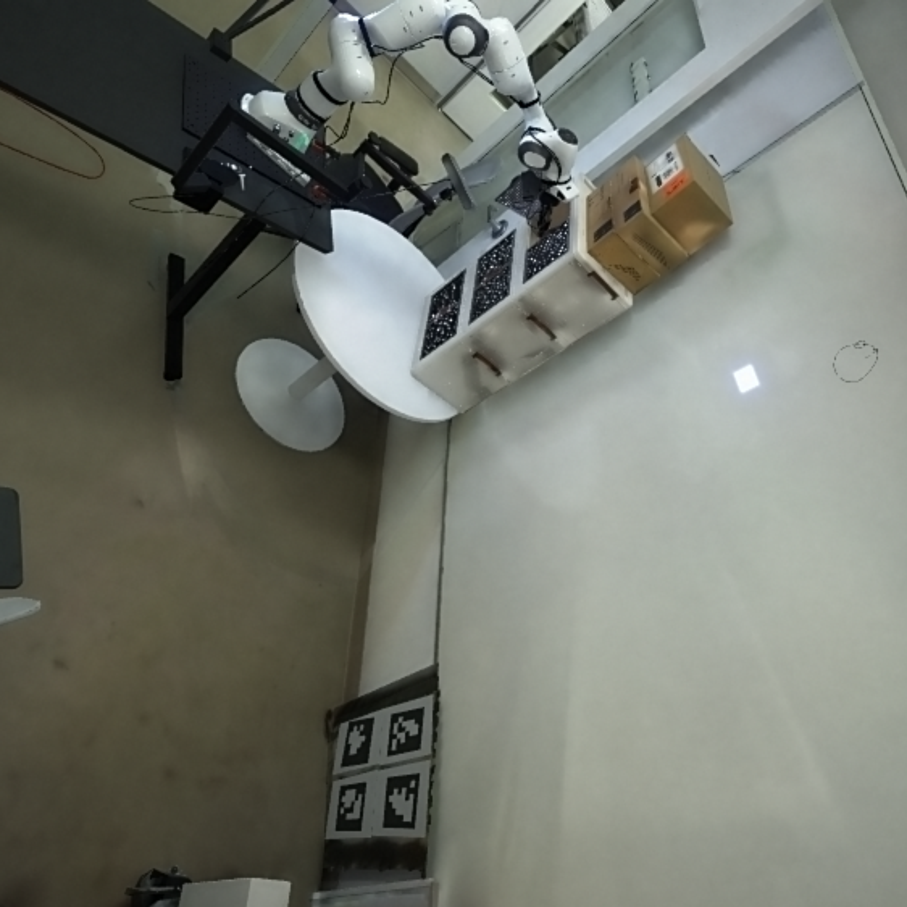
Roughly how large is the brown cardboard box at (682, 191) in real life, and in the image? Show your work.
Actual size ≈ 33.3 cm
Edges: (654, 158), (718, 233)
Apparent size = √((718 − 654)² + (233 − 158)²) = 99 px
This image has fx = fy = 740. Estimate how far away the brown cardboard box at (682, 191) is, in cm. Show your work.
Depth = focal length × actual size ÷ apparent size = 740 × 33.3 ÷ 99 = 248.9 cm
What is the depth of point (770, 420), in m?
2.007
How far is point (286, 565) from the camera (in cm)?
298.8
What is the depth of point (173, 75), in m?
2.095
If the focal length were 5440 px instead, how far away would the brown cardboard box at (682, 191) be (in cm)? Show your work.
Depth = focal length × actual size ÷ apparent size = 5440 × 33.3 ÷ 99 = 1829.8 cm
